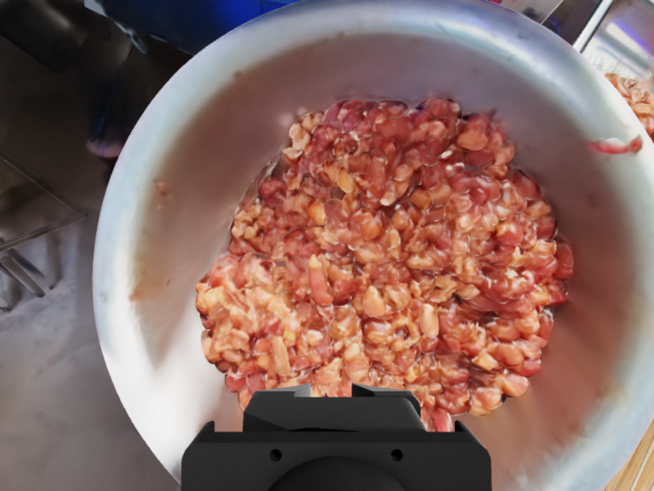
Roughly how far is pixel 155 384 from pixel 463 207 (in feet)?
1.026

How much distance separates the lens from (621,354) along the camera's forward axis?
22.6 cm

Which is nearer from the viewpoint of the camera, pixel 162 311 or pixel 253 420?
pixel 253 420

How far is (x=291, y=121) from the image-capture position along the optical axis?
32.1cm

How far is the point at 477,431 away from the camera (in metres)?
0.278

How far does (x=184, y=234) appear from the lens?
0.282 m

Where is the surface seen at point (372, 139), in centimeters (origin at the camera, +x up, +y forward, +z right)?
(11.3, 28.9, 4.8)

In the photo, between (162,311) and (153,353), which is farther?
(162,311)

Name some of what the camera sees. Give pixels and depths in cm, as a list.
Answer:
- black folding stool [76, 217]: 58.9 cm
- pink orange meat chunk [358, 360]: 27.0 cm

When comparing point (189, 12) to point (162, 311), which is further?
point (189, 12)

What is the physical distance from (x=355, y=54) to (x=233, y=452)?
302mm

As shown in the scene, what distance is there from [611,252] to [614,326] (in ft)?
0.208

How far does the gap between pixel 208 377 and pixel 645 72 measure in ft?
2.367

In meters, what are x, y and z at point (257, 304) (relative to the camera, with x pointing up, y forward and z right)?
(-0.061, 0.279, -0.071)

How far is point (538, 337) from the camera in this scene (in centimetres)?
27.1

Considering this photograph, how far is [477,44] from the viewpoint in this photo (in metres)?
0.230

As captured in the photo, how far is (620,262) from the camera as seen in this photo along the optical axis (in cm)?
23.5

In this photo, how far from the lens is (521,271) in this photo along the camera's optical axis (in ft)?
0.888
